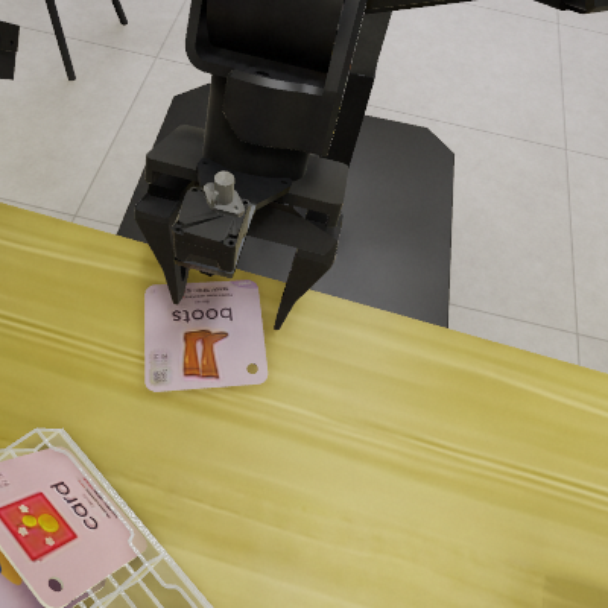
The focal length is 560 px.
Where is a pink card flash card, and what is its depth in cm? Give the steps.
Location: (23, 509)
Edge pixels: (4, 460), (97, 583)
Span in pixels = √((97 - 4)² + (583 - 460)²) = 154 px
True span ≈ 7.9 cm
Depth = focal length × true span / span in pixels = 560 × 7.9 / 154 = 28.7 cm
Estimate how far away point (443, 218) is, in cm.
107.6
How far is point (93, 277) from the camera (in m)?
0.391
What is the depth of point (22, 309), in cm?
37.4
